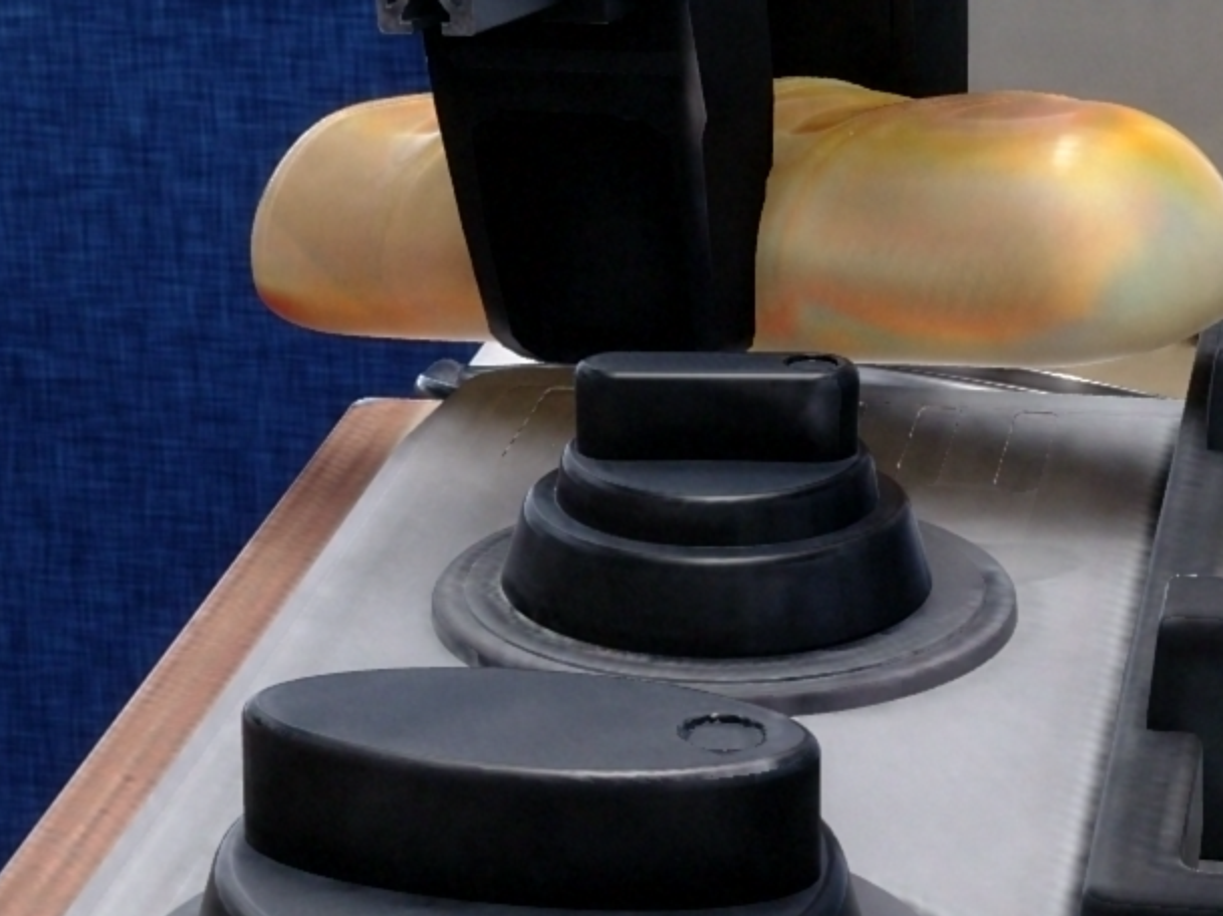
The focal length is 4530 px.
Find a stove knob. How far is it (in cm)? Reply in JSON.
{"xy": [713, 491], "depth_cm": 37.1}
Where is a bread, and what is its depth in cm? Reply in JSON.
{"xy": [1045, 248], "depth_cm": 39.6}
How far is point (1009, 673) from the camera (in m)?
0.373
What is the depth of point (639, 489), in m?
0.372
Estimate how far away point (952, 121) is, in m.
0.406
